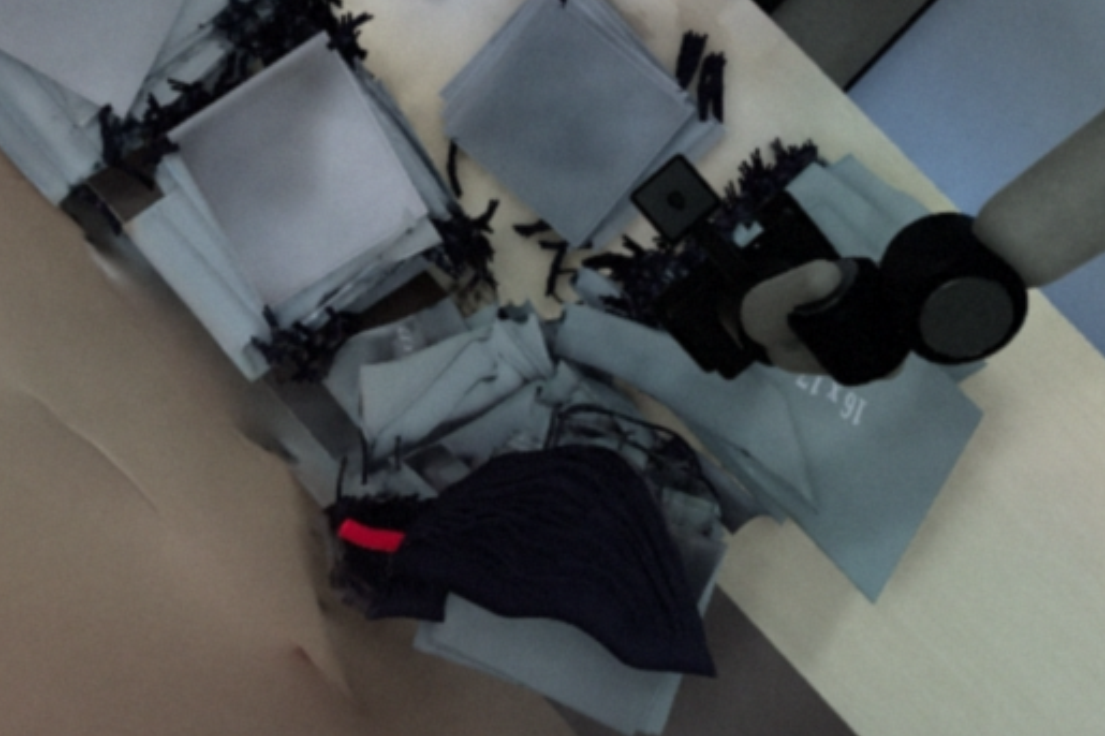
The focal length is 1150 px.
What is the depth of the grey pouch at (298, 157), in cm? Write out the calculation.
True span ≈ 16.9 cm
Edges: (250, 79), (358, 255)
Span in the image = √((358 − 250)² + (255 − 79)²) = 206 px
Distance = focal length × true span ÷ span in the image = 1150 × 16.9 ÷ 206 = 94.3 cm
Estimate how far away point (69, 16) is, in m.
1.007
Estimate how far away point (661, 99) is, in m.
1.024
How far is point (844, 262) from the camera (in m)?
0.630
